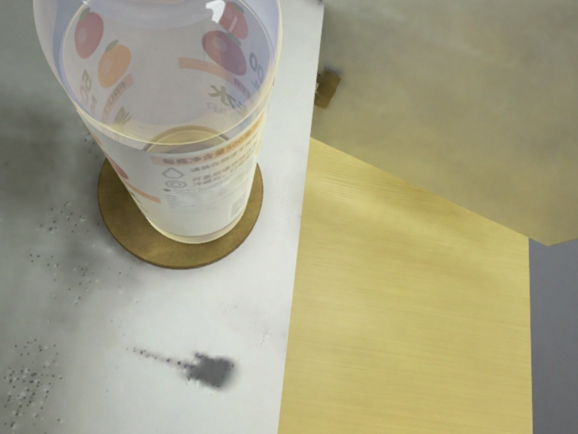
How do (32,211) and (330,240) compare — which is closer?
(32,211)

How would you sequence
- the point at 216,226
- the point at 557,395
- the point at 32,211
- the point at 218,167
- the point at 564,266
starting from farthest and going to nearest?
the point at 564,266 > the point at 557,395 > the point at 32,211 > the point at 216,226 > the point at 218,167

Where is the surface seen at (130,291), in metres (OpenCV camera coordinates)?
(-0.091, 0.043, 0.240)

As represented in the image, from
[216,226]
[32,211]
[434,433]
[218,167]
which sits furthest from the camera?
[434,433]

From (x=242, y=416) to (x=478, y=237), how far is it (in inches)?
21.16

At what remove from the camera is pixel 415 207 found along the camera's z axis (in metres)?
0.65

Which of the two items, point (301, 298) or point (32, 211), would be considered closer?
point (32, 211)

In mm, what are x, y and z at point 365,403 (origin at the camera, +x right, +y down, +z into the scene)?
(103, 251, 563)

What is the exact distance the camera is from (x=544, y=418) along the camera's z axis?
53.76 inches

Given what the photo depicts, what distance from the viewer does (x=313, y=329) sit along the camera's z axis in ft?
1.89

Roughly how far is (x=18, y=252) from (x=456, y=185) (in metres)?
0.42

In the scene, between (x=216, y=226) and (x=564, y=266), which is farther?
(x=564, y=266)

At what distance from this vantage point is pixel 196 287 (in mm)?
247

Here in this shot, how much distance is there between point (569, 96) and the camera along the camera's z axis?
304 millimetres

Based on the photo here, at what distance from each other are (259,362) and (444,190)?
1.122ft

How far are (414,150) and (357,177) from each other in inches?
8.17

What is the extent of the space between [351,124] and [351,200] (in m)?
0.21

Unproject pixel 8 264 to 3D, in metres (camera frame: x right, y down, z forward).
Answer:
(-0.157, 0.027, 0.234)

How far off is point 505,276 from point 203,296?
0.56 m

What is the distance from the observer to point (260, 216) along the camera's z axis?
264mm

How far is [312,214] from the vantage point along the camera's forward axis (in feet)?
2.03

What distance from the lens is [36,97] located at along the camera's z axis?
0.26 meters

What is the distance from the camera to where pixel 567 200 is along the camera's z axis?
0.42 meters
